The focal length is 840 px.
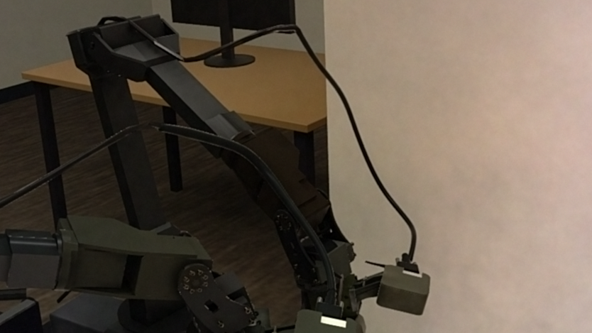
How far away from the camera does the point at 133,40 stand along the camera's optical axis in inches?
37.20

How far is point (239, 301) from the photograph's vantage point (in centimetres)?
67.7

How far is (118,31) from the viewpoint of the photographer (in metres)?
0.930

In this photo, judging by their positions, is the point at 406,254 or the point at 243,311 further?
the point at 406,254

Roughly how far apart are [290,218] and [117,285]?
0.235 m

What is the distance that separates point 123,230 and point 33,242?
0.076 metres

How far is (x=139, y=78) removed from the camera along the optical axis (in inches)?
36.21

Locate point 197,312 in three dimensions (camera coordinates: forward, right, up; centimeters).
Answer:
(65.5, -7.7, -11.4)

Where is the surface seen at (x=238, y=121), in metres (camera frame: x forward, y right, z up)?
(0.898, -0.061, 0.049)

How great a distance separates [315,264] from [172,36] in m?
0.322

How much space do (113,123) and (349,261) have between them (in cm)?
34.1

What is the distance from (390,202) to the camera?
1012 millimetres

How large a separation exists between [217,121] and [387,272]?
0.769 ft

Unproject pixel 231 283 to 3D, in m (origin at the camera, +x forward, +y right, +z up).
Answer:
(0.688, -0.053, -0.096)

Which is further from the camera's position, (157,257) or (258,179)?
(258,179)

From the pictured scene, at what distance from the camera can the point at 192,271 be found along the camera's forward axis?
638 millimetres

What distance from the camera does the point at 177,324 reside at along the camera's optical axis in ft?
3.386

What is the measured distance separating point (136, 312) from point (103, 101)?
0.866 ft

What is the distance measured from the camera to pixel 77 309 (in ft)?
3.775

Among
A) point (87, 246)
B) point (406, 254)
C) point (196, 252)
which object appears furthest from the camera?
point (406, 254)

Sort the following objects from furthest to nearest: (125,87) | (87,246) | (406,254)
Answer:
(125,87), (406,254), (87,246)

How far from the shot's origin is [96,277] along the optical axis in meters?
0.624

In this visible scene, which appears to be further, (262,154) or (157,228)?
(157,228)
